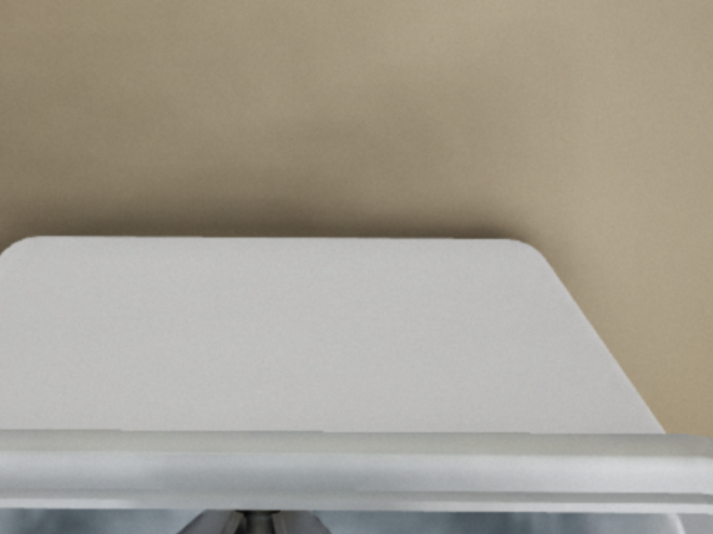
How far away does the surface at (92, 365) sit from the point where this was shot?
=> about 179 mm
Length of the straight line joining the surface at (257, 244) and the surface at (698, 387)?
=> about 81 mm
depth of the surface at (415, 21)
=> about 231 mm
Report the depth value at the surface at (284, 163).
=> about 238 mm
